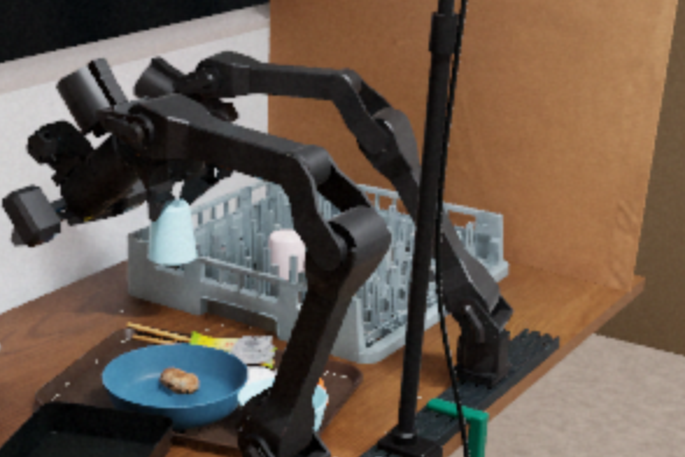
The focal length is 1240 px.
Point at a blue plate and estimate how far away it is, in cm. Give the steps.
Location: (227, 374)
Endpoints: (105, 385), (246, 385)
Span in the image = 246 - 105 = 141 px
Actual span: about 19.5 cm
Depth = focal length * actual span / span in the image = 1240 * 19.5 / 141 = 171.5 cm
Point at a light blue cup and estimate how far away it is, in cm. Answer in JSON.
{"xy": [171, 225], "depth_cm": 187.2}
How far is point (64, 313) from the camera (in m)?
2.02
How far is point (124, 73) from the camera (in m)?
2.11
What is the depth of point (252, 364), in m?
1.85
